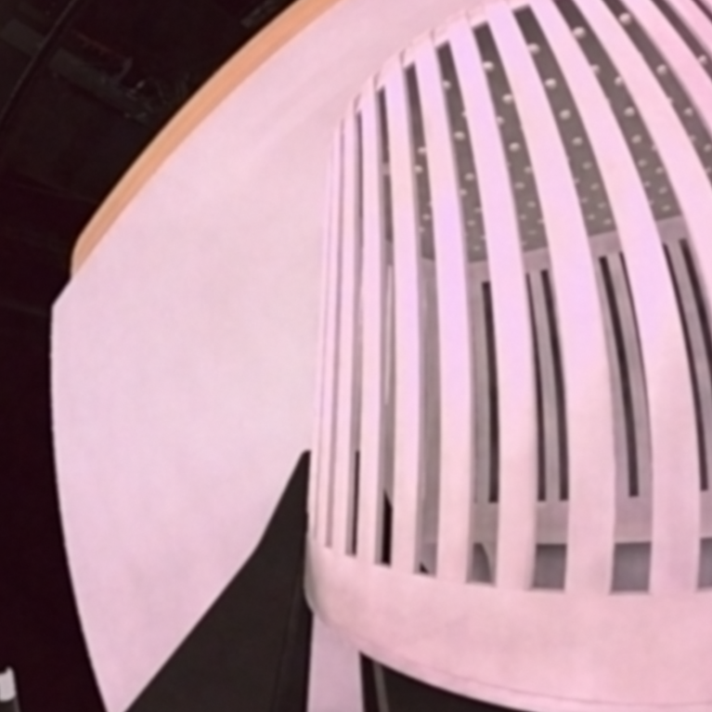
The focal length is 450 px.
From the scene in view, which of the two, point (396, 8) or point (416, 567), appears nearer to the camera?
point (416, 567)

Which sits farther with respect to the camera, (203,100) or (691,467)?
(203,100)

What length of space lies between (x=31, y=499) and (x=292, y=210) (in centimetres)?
109.0

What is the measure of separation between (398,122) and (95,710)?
4.016 feet

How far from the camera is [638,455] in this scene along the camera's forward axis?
3.97 inches

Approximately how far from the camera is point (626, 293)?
0.370ft

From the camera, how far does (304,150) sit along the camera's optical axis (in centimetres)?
21.2

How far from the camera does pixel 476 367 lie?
0.448 ft

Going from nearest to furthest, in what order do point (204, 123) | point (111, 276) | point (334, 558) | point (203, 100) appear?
point (334, 558), point (204, 123), point (111, 276), point (203, 100)

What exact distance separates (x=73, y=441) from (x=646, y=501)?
14.79 inches

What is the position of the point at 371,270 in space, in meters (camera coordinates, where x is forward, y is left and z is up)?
(0.060, -0.002, 0.012)

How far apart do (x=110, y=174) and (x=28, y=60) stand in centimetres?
52.1

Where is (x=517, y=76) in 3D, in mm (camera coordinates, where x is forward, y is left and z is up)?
(46, -21, 35)

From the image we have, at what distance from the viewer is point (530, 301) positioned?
139 mm

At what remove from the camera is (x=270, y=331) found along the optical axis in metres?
0.201

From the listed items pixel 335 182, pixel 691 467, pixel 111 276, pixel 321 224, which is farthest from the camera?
pixel 111 276

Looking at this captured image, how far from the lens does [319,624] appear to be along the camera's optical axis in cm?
15.9

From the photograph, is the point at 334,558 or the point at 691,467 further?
the point at 334,558

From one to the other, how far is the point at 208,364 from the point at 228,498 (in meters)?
0.070

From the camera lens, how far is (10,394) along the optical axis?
927 mm

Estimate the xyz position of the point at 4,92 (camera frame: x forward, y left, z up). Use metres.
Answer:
(0.822, 0.974, 0.764)

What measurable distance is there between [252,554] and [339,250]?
52mm

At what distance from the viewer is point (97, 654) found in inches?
9.89
